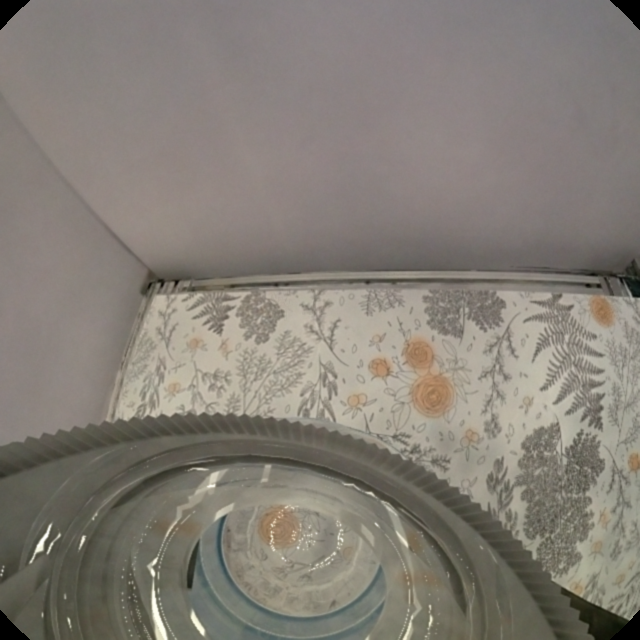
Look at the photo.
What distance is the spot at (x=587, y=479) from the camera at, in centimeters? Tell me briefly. The distance from the camera to the spot at (x=587, y=479) is 16.7 cm.
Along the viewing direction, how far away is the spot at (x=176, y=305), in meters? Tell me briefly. The spot at (x=176, y=305) sits 0.358 m from the camera.
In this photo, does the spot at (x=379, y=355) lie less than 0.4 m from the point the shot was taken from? yes
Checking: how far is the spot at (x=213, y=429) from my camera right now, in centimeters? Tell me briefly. The spot at (x=213, y=429) sits 1.8 cm from the camera.
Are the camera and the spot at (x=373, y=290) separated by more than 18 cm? yes
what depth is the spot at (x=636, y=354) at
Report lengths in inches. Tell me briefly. Seen from the camera, the spot at (x=636, y=354) lies at a depth of 7.8 in.
